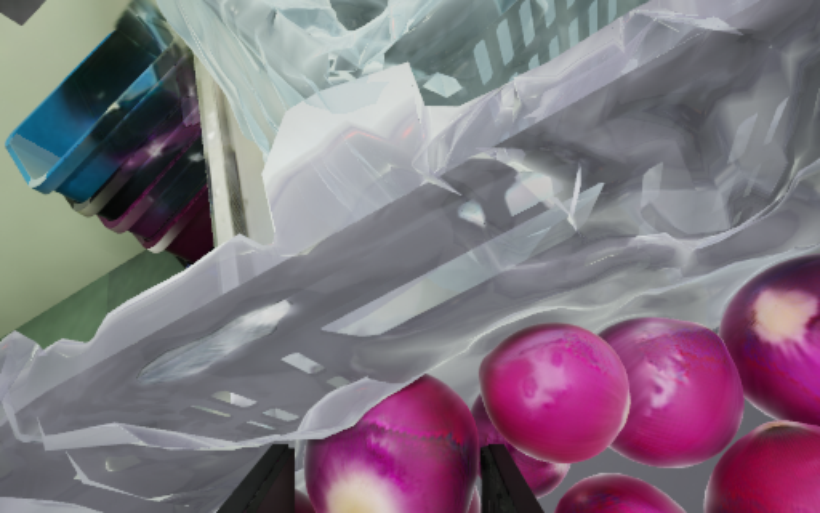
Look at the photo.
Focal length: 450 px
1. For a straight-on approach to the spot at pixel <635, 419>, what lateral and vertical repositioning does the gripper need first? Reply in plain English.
Slide 0.114 m to the right and 0.013 m up.
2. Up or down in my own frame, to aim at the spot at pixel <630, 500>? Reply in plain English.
Down, in its own frame.
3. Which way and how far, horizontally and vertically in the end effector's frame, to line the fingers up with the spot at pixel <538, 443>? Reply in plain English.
In the gripper's frame, pointing the fingers straight at the spot at pixel <538, 443> calls for a shift of 0.062 m to the right and 0.012 m up.
